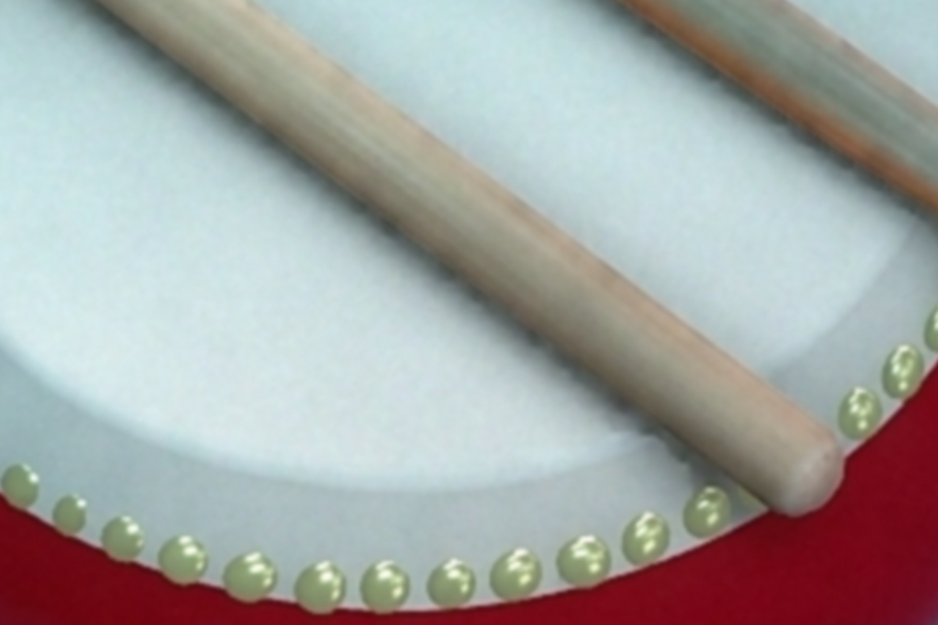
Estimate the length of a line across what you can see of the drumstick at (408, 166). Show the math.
True span ≈ 1.5 cm
Opposite edges: (376, 210), (434, 133)
Span in the image = √((434 − 376)² + (210 − 133)²) = 96 px
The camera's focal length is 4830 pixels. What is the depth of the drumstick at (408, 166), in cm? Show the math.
Depth = focal length × true span ÷ span in the image = 4830 × 1.5 ÷ 96 = 75.5 cm
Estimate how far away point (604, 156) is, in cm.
79.3
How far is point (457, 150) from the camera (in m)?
0.794
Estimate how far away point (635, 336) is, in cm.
75.6
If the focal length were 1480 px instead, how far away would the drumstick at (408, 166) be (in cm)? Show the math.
Depth = focal length × true span ÷ span in the image = 1480 × 1.5 ÷ 96 = 23.1 cm
